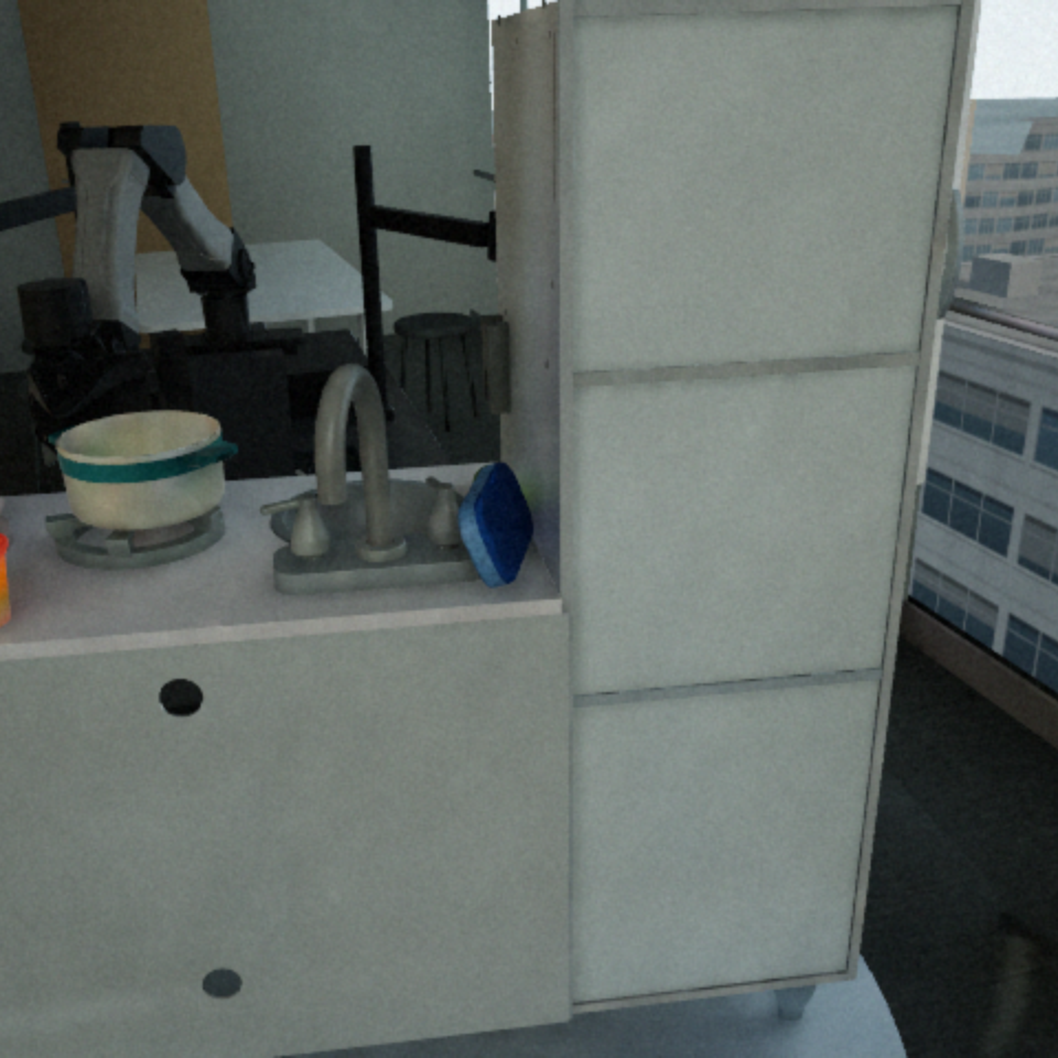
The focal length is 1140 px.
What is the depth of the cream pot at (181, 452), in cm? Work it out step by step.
Real size ≈ 13.0 cm
Edge pixels: (64, 483), (233, 455)
Size in the image = √((233 − 64)² + (483 − 455)²) = 171 px
Depth = focal length × real size ÷ size in the image = 1140 × 13.0 ÷ 171 = 86.7 cm
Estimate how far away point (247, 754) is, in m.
0.806
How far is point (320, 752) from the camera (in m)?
0.812
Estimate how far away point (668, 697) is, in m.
0.842
